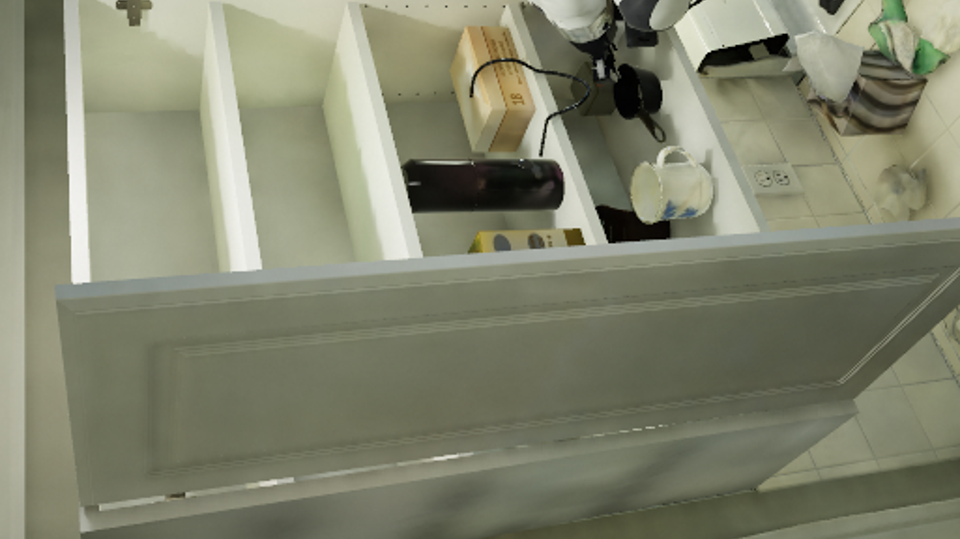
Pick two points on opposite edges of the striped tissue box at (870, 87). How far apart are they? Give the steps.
Physical size ≈ 16.3 cm
Opposite edges: (841, 136), (888, 58)
Apparent size = √((888 − 841)² + (136 − 58)²) = 91 px
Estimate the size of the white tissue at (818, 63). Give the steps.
Physical size ≈ 10.2 cm
Opposite edges: (797, 55), (856, 77)
Apparent size = √((856 − 797)² + (77 − 55)²) = 63 px
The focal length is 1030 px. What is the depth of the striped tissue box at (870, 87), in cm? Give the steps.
Depth = focal length × physical size / apparent size = 1030 × 16.3 / 91 = 184.5 cm
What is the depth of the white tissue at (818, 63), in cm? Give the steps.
Depth = focal length × physical size / apparent size = 1030 × 10.2 / 63 = 166.8 cm
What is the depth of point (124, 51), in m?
1.52
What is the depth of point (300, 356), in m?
0.84
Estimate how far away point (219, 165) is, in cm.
143.4
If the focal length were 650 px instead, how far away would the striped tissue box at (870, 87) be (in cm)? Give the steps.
Depth = focal length × physical size / apparent size = 650 × 16.3 / 91 = 116.4 cm
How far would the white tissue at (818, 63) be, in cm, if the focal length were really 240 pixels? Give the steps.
Depth = focal length × physical size / apparent size = 240 × 10.2 / 63 = 38.9 cm
